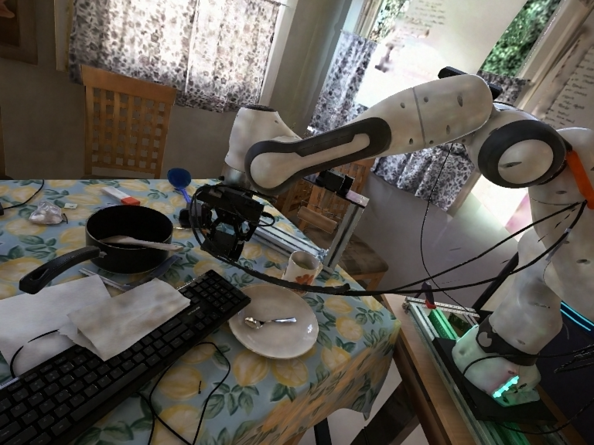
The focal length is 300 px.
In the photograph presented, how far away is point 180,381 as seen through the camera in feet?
1.775

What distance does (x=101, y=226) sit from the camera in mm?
761

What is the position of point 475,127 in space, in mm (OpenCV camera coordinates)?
(291, -155, 494)

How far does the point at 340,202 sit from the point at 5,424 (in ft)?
5.679

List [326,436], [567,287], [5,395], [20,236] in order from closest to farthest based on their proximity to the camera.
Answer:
[5,395] < [567,287] < [20,236] < [326,436]

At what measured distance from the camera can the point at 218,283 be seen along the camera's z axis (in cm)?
71.8

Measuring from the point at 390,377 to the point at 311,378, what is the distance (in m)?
1.263

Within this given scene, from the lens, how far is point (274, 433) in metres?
0.622

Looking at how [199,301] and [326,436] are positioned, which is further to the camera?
[326,436]

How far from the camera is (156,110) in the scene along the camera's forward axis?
1.608 metres

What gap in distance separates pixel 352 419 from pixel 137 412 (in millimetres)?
1204

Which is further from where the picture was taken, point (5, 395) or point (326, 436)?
point (326, 436)

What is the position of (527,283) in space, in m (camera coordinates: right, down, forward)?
(0.501, 0.132, 0.658)

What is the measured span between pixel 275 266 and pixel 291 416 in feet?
1.286

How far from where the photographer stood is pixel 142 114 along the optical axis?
159.3 centimetres

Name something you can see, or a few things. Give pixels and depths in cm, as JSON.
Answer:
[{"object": "chair", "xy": [146, 89], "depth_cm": 156.4}, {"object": "black computer keyboard", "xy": [48, 404], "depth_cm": 42.7}, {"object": "aluminum frame stand", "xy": [286, 241], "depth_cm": 98.5}, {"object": "blue utensil", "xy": [178, 181], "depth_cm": 114.2}, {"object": "white plate", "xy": [278, 306], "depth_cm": 76.5}, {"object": "black pot", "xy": [129, 220], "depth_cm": 81.0}]

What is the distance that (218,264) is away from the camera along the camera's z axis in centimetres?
84.0

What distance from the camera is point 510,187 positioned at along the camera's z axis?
473 mm
